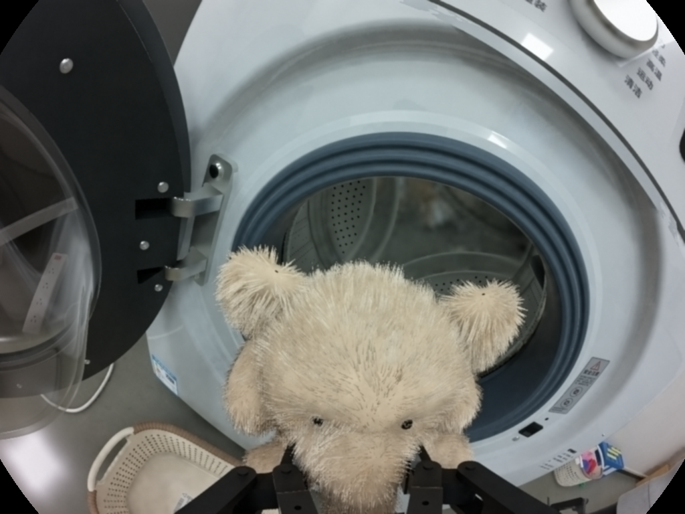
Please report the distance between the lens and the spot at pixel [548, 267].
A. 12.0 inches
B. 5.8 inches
B
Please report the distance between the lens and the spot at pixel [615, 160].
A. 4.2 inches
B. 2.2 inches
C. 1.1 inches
A
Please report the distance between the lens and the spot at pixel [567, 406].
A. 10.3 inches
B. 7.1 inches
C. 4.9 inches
B
